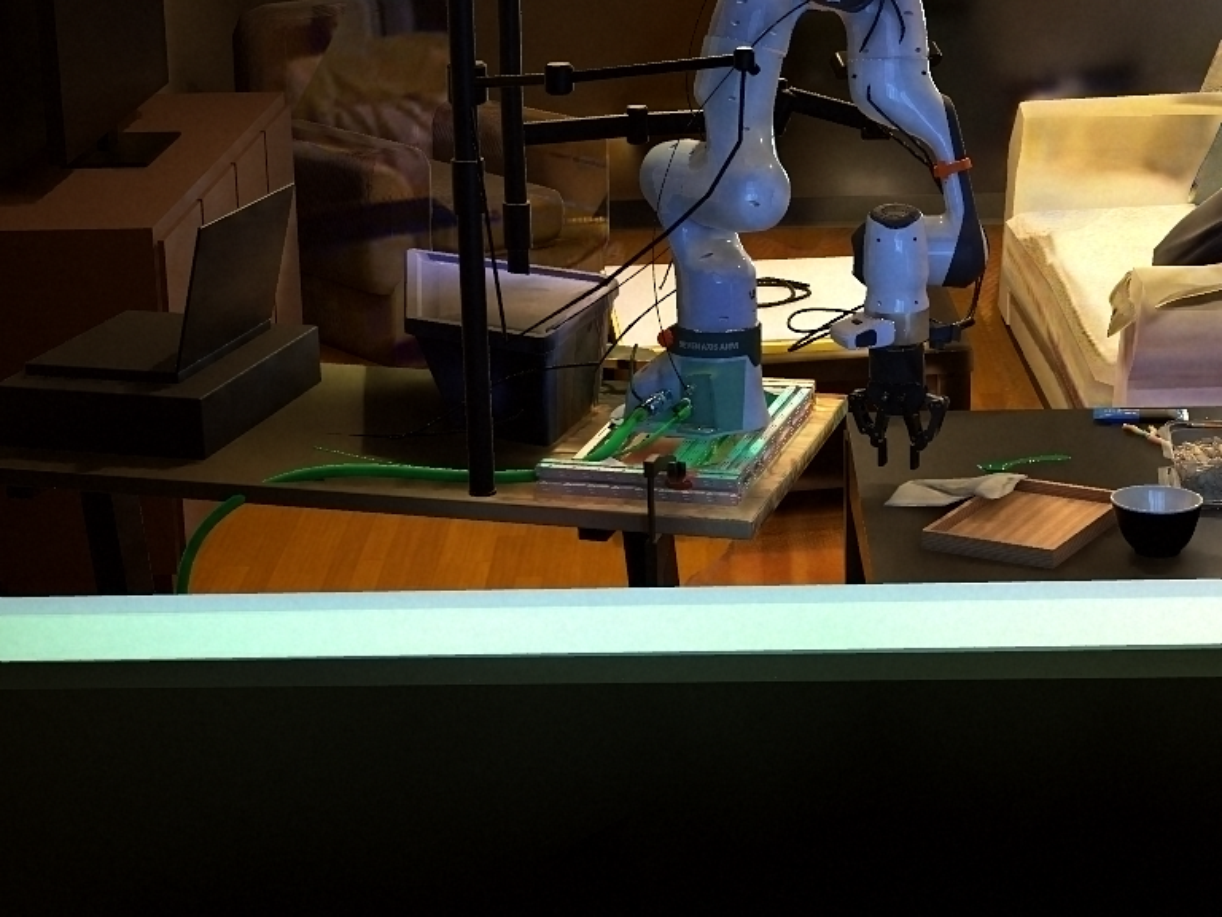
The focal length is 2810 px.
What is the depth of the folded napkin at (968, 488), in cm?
397.5
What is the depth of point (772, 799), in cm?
256.5
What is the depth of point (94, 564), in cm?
419.8
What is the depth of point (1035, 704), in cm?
252.9
